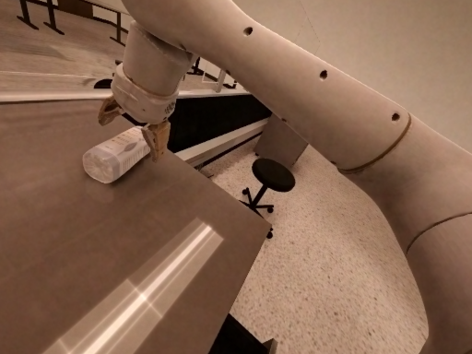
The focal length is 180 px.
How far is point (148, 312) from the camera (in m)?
0.223
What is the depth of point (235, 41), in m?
0.163
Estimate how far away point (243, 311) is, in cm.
101.9
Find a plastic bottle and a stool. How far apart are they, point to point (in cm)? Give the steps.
Plastic bottle: pixel (105, 158), depth ~ 31.6 cm
Stool: pixel (274, 181), depth ~ 121.6 cm
Gap across the image ~ 53.3 cm
Depth gap = 121.6 - 31.6 = 90.0 cm
Distance = sqrt(gap across the image**2 + depth gap**2) = sqrt(53.3**2 + 90.0**2) = 104.6 cm
